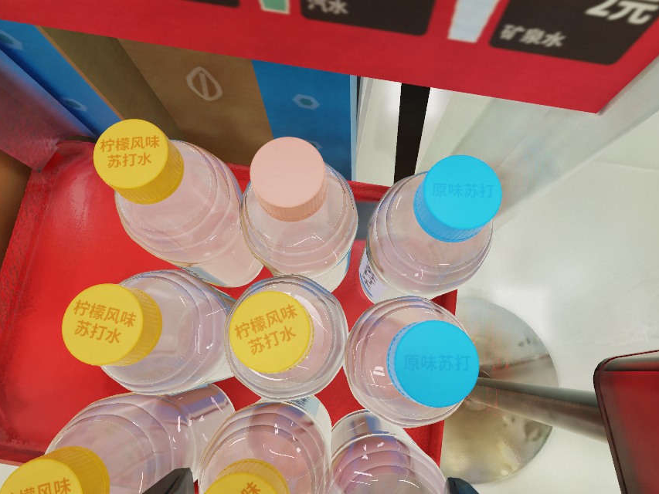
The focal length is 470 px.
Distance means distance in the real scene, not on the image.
- How far apart, point to point, are the spot at pixel (x=380, y=41) and the spot at pixel (x=645, y=29)?
- 8.1 cm
- How far is the spot at pixel (x=464, y=29) from the spot at pixel (x=453, y=336)?
- 10.3 cm
- What is the distance between the camera and the spot at pixel (x=17, y=483)?
- 16.3 cm
- From where the camera is, is the spot at pixel (x=464, y=29) the more distant one compared to the spot at pixel (x=433, y=182)? (Y/N)
- N
- What is the distance between the spot at pixel (x=17, y=483) and the spot at pixel (x=433, y=182), measured point to point?
- 18.0 cm
